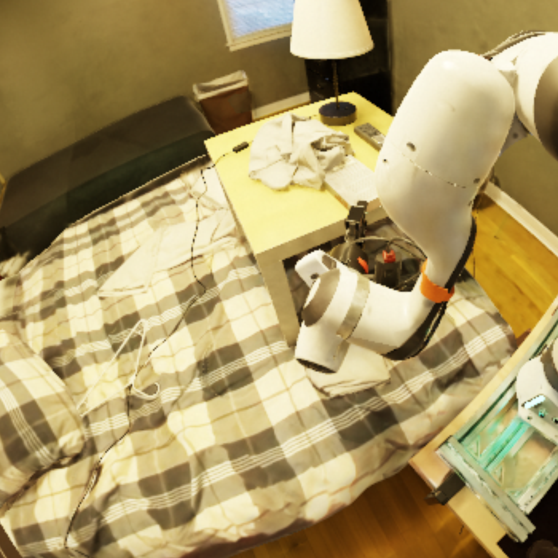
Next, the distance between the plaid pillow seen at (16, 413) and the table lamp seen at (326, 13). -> 1373 millimeters.
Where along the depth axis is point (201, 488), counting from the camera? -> 808 millimeters.
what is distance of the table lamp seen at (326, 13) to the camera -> 674 millimeters.
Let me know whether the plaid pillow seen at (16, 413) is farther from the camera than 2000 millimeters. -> No.
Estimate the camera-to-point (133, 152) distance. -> 2150 millimeters.
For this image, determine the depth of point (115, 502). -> 795 millimeters.
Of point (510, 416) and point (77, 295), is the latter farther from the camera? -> Yes.
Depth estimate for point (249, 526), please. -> 791 millimeters.
